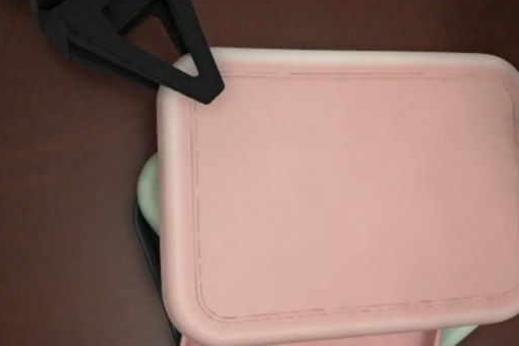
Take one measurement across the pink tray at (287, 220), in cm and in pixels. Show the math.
True size ≈ 16.4 cm
Opposite edges: (341, 51), (353, 337)
Size in the image = √((353 - 341)² + (337 - 51)²) = 286 px
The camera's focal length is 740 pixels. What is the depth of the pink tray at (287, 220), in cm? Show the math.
Distance = focal length × true size / size in the image = 740 × 16.4 / 286 = 42.4 cm
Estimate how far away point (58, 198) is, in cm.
52.2
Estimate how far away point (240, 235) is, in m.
0.404
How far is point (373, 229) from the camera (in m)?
0.429
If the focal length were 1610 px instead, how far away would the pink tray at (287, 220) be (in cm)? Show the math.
Distance = focal length × true size / size in the image = 1610 × 16.4 / 286 = 92.3 cm
